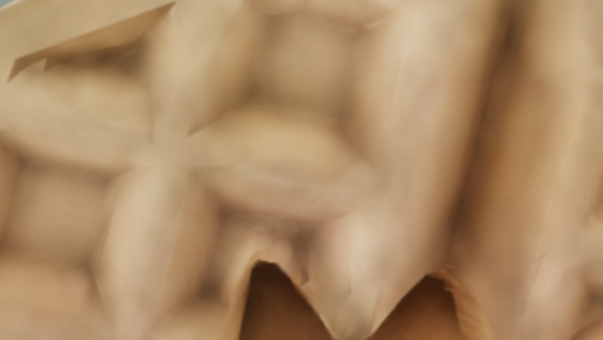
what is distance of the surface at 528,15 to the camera Somewhere near 6 cm.
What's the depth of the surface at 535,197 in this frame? Its depth is about 6 cm.
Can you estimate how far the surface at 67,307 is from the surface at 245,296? 1 cm or so.
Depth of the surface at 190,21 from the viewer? 6 cm.
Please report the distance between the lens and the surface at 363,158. That's 6 cm.
